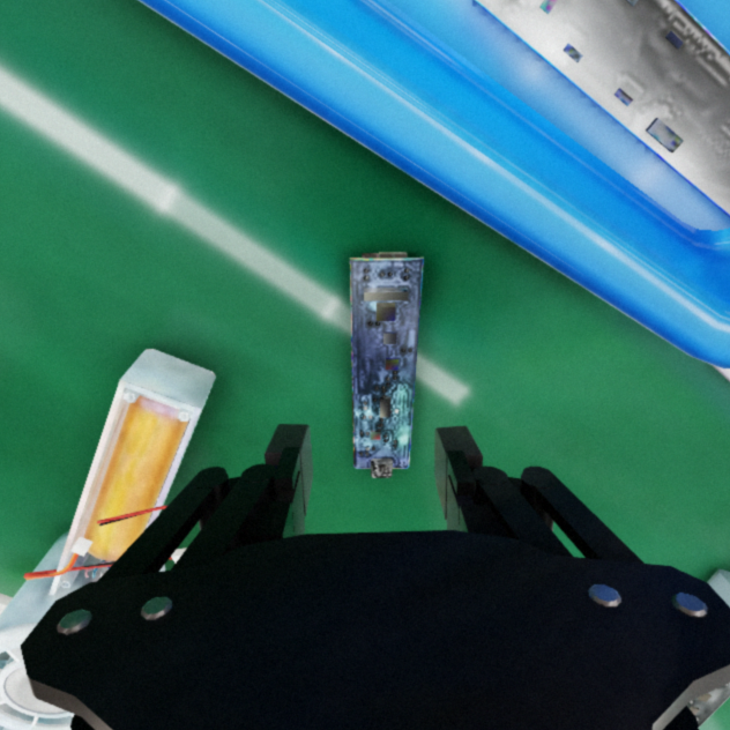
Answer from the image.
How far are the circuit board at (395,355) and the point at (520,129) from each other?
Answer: ~8.2 cm
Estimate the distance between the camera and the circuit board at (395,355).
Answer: ~17.3 cm
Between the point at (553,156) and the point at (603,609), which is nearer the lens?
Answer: The point at (603,609)
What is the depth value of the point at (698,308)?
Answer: ~11.4 cm
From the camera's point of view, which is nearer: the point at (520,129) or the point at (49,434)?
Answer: The point at (520,129)
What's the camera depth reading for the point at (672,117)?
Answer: ~11.6 cm
